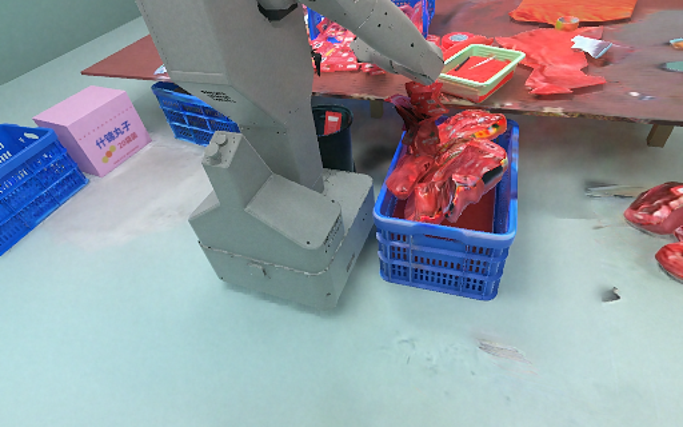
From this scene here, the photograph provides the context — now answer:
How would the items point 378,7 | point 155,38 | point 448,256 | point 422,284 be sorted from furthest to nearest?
point 422,284
point 448,256
point 378,7
point 155,38

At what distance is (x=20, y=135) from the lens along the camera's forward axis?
2.03 metres

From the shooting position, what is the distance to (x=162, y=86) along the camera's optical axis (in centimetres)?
220.4

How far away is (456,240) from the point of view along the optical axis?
1186 mm

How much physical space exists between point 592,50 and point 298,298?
1.52 m

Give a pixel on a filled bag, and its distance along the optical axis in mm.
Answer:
(479,163), 1210 mm

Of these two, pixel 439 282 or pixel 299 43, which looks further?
pixel 439 282

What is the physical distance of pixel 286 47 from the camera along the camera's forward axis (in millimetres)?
1033

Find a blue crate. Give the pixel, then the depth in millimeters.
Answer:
[26, 204], 1839 millimeters

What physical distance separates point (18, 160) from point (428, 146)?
1.83m

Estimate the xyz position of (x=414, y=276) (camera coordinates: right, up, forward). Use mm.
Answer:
(259, -225, 1379)

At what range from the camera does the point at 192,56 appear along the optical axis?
0.85m

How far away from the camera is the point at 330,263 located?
46.96 inches

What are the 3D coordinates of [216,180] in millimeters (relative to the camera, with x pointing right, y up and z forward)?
(-331, 87, 1030)

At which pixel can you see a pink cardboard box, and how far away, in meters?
[99,130], 2.068 meters

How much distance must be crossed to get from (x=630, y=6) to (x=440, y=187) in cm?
158.9

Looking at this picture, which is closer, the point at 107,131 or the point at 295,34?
the point at 295,34

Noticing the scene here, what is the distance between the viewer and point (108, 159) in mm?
2151

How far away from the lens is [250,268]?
1.27 meters

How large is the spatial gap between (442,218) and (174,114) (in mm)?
1738
